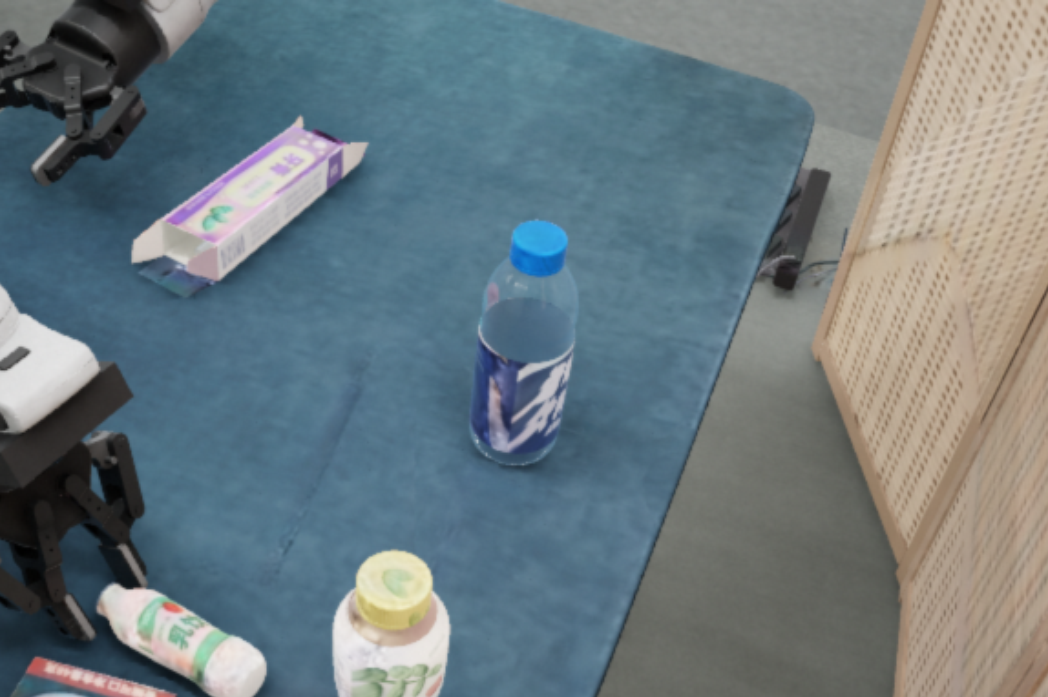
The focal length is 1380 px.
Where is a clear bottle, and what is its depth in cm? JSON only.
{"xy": [526, 416], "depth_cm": 101.2}
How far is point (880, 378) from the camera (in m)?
2.025
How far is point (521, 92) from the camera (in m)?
1.412
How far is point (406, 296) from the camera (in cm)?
117.9
